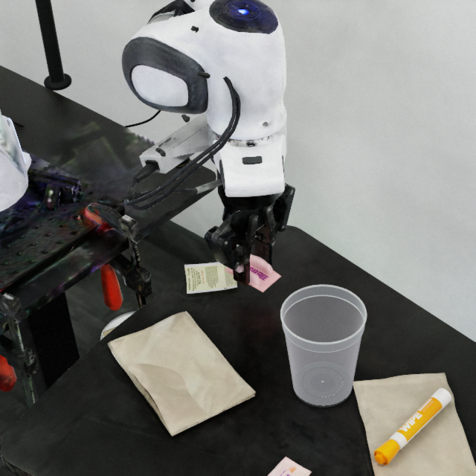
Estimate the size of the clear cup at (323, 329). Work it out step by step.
Actual size ≈ 13.6 cm
Endpoints: (323, 285), (323, 407)
Size in pixels = 407 − 285 = 122 px
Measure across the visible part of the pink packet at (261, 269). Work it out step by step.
Actual size ≈ 3.3 cm
Endpoints: (249, 281), (268, 263)
Size in pixels = √((268 − 249)² + (281 − 263)²) = 26 px
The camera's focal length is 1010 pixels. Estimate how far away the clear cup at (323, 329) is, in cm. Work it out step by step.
Distance from the camera = focal length × actual size / size in pixels = 1010 × 13.6 / 122 = 112.6 cm
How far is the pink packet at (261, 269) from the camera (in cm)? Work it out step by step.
Distance from the camera = focal length × actual size / size in pixels = 1010 × 3.3 / 26 = 128.2 cm
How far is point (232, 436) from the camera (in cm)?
110.2
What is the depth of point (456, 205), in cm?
204.7
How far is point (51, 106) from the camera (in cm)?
168.9
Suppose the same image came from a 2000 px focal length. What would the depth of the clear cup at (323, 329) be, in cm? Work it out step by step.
Distance from the camera = focal length × actual size / size in pixels = 2000 × 13.6 / 122 = 223.0 cm
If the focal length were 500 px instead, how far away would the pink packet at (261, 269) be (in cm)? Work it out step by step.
Distance from the camera = focal length × actual size / size in pixels = 500 × 3.3 / 26 = 63.5 cm
